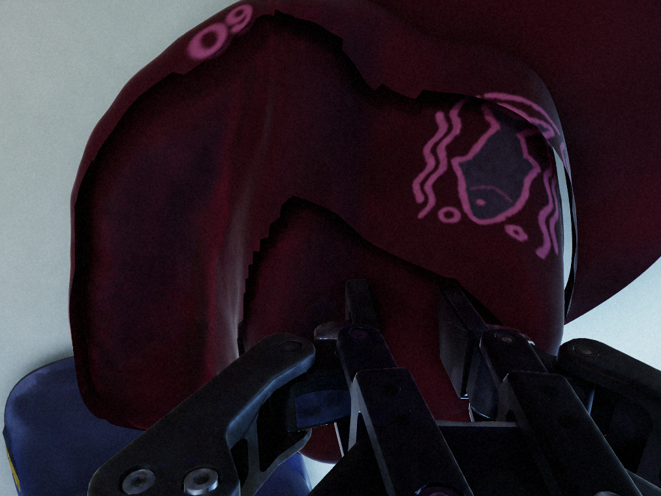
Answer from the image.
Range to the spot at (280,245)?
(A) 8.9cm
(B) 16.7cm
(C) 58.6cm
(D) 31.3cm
(B) 16.7cm
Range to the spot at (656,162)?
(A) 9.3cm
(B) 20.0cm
(B) 20.0cm
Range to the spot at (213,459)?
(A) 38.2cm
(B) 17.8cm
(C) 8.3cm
(C) 8.3cm
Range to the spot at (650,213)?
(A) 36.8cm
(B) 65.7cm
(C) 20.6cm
(C) 20.6cm
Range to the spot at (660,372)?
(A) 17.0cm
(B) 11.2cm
(B) 11.2cm
